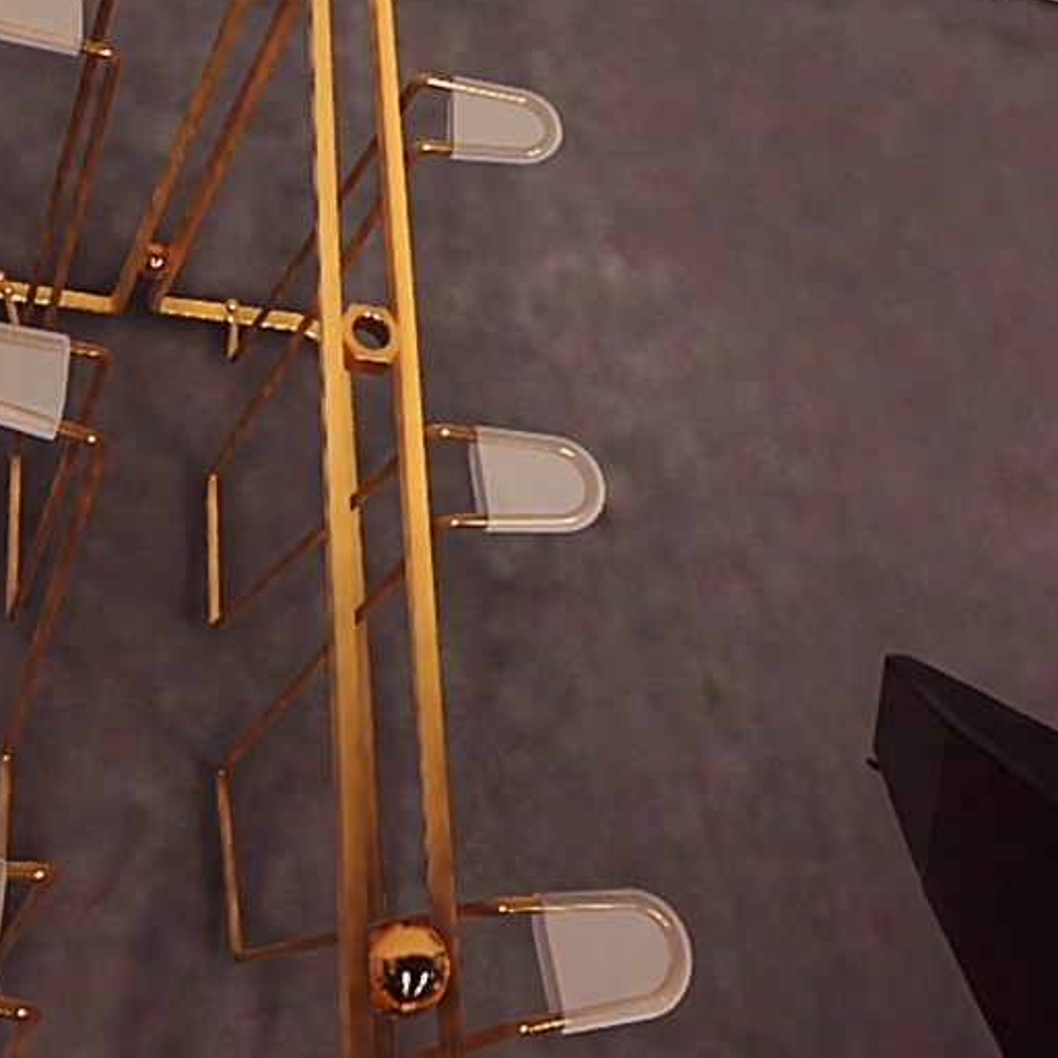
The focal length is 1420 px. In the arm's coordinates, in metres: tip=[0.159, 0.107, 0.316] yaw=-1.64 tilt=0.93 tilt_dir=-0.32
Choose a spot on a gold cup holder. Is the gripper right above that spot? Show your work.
Gold cup holder: pixel (617, 962)
Spot straight below the gripper: (39, 1041)
Error right in the image ~ 0.066 m
Error up in the image ~ -0.005 m, ignoring height (the point only appears above the landing spot because of the viewpoint)
Image right, in the arm's axes = (cos(yaw), sin(yaw)) = (cos(-1.64), sin(-1.64)) = (-0.069, -0.998)
Image up, in the arm's axes = (-sin(yaw), cos(yaw)) = (0.998, -0.069)
Move = error right * image right + error up * image up = 0.066 * (-0.069, -0.998) + (-0.005) * (0.998, -0.069) = (-0.010, -0.066) m
Target = tip + move = (0.159, 0.107) + (-0.010, -0.066) = (0.149, 0.041) m
Length of the move = sqrt((-0.010)**2 + (-0.066)**2) = 0.067 m
Lined up (within 0.02 m)? 0.067 >= 0.02, so no
